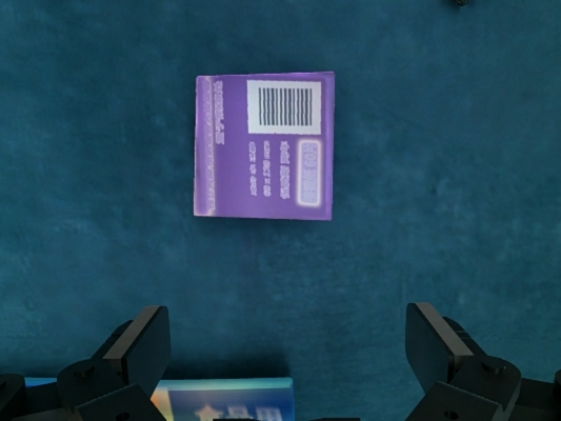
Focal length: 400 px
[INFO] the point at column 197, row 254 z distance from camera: 9.6 inches
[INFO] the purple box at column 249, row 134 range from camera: 7.3 inches
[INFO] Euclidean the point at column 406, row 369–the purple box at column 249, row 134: 7.2 inches
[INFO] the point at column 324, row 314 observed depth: 9.9 inches
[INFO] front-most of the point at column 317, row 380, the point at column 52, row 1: The point at column 52, row 1
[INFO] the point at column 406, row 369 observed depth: 10.1 inches
